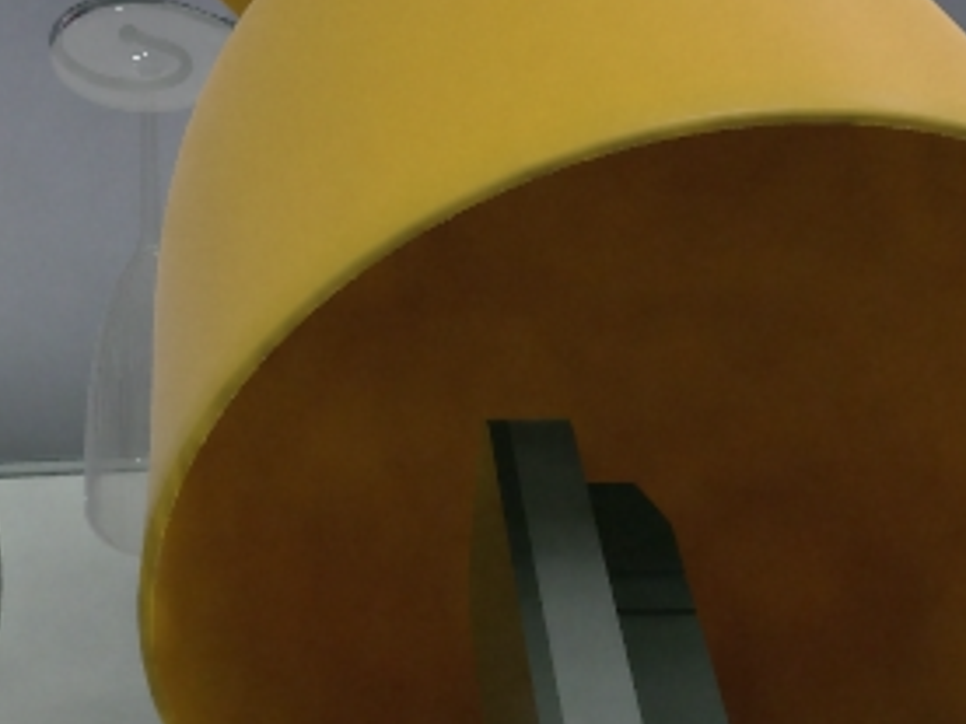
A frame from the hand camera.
**Question:** Would a 6 cm advance of the TCP along its approach vector fall short of the point at (953,382)?
**Answer:** Nope.

**Question:** How much further along its pointing direction must the tool tip go to reach the level of the point at (859,599)? Round it. Reply in plain English.
**Answer:** 2 cm.

**Question:** To center the gripper on the point at (953,382), go left or right? Reply in plain English.
**Answer:** Should be right.

